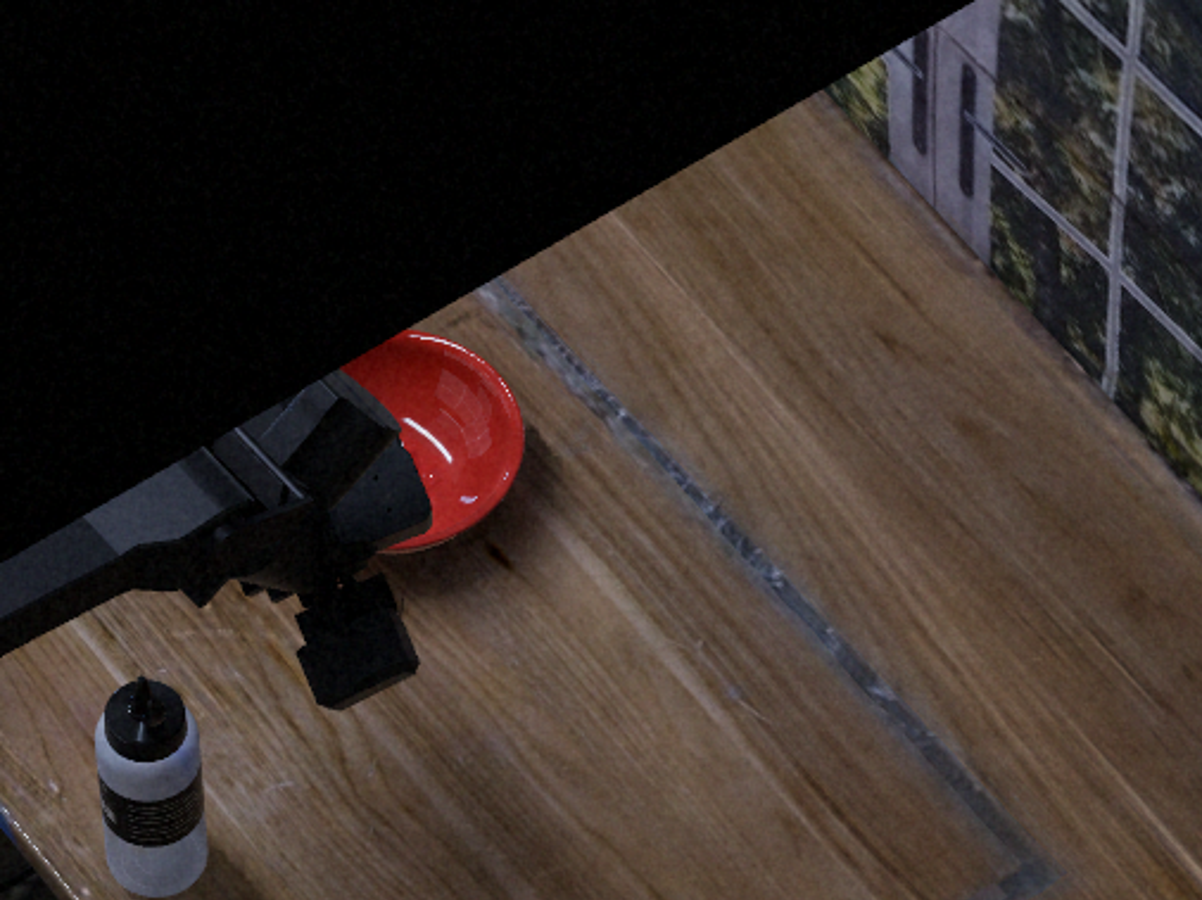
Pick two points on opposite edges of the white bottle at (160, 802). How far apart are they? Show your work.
Actual size ≈ 6.0 cm
Endpoints: (102, 807), (203, 799)
Size in the image = √((203 - 102)² + (807 - 799)²) = 101 px
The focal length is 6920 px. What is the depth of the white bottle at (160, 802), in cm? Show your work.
Distance from the camera = focal length × actual size / size in the image = 6920 × 6.0 / 101 = 411.1 cm
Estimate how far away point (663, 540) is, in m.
4.311
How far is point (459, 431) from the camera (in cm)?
432.6
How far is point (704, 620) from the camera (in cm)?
428.1
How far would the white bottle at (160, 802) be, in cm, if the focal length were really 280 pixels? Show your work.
Distance from the camera = focal length × actual size / size in the image = 280 × 6.0 / 101 = 16.6 cm
